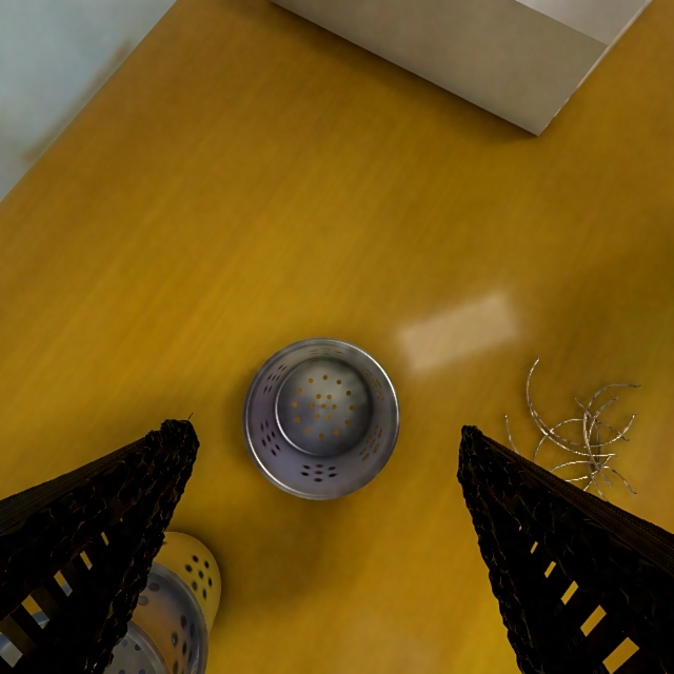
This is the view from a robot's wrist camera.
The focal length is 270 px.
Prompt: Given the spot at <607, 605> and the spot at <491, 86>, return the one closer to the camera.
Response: spot at <607, 605>

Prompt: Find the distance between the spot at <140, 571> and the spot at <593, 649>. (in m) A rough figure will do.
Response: 0.10

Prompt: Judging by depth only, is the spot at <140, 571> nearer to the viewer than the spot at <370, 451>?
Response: Yes.

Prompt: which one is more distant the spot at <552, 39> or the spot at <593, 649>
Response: spot at <552, 39>

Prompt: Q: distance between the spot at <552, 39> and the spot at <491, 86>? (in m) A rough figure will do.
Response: 0.04

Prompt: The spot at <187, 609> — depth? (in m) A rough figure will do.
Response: 0.12

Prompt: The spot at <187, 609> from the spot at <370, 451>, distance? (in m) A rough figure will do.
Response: 0.10

